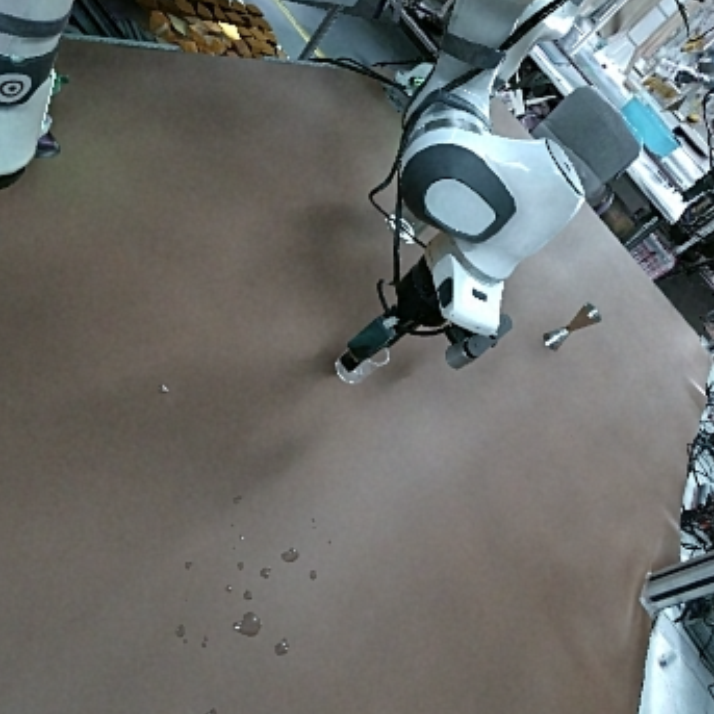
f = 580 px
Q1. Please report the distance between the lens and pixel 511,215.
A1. 52.6 centimeters

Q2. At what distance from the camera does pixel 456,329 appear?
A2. 62.8 centimeters

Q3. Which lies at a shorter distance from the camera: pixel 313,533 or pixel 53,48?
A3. Pixel 53,48

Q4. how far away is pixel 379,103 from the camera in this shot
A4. 130.7 centimeters

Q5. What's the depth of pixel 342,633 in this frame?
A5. 61.5 centimeters

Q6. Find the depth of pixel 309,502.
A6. 66.7 centimeters

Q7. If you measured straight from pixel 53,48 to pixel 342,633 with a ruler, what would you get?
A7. 62.1 centimeters

